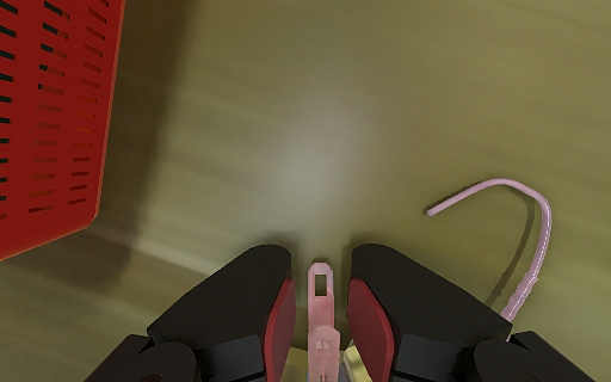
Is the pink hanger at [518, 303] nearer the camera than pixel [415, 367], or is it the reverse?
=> Pixel [415, 367] is closer to the camera.
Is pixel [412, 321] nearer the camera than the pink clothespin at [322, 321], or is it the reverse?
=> Pixel [412, 321] is closer to the camera.
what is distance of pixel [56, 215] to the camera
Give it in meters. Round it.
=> 0.10 m, roughly.
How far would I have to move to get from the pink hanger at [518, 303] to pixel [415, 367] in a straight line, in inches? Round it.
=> Roughly 4 in.
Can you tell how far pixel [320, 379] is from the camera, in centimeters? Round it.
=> Roughly 10 cm.
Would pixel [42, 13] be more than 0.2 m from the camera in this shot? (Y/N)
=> N
